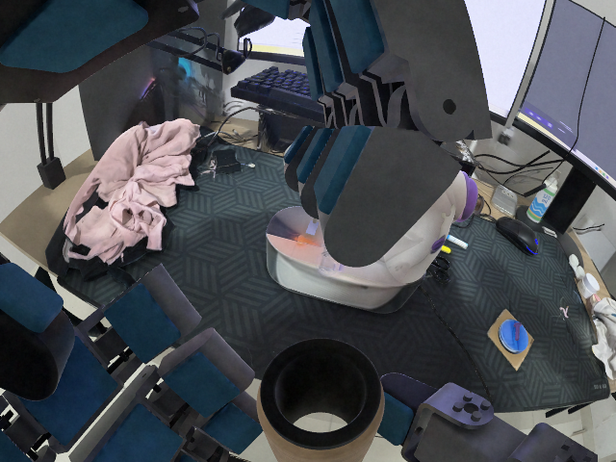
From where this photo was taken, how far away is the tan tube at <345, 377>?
Around 8.1 centimetres.
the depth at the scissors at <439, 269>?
Around 37.1 centimetres.
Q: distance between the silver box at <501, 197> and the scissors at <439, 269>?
Around 40.8 centimetres.
